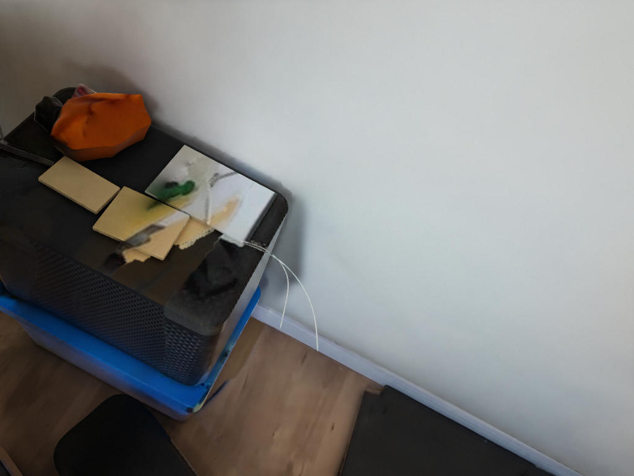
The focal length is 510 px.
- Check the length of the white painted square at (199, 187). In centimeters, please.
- 18.6 centimetres.
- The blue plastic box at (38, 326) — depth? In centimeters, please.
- 96.1 centimetres.
